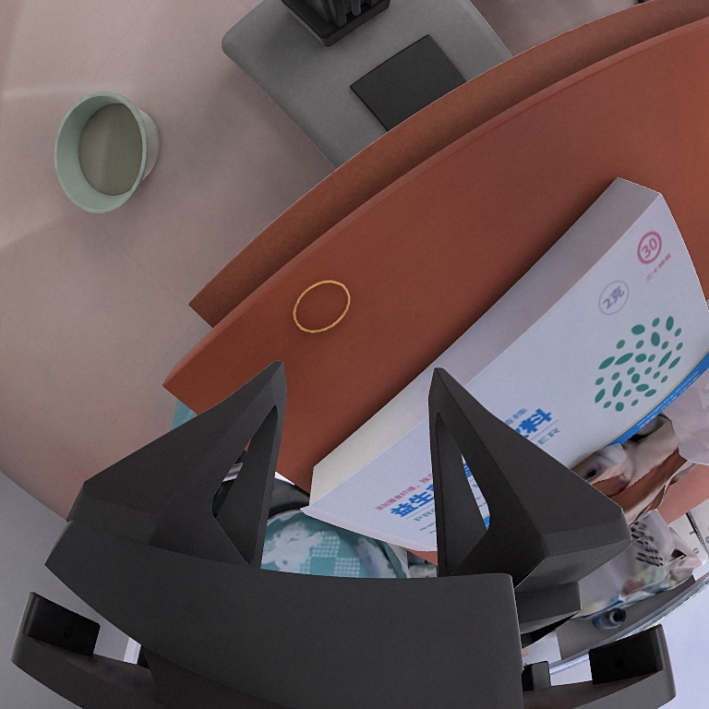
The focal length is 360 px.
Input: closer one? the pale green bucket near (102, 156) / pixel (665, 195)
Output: pixel (665, 195)
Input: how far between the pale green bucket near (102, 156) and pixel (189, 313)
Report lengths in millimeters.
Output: approximately 587mm
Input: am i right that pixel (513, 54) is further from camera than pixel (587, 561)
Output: yep
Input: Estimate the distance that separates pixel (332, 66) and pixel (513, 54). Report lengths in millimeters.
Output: approximately 495mm
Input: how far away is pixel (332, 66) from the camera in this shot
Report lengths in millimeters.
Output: approximately 538mm
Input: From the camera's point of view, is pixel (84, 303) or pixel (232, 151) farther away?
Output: pixel (84, 303)
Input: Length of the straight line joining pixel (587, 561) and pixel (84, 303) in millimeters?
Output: approximately 1494mm
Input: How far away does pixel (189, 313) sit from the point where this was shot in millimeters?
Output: approximately 1100mm
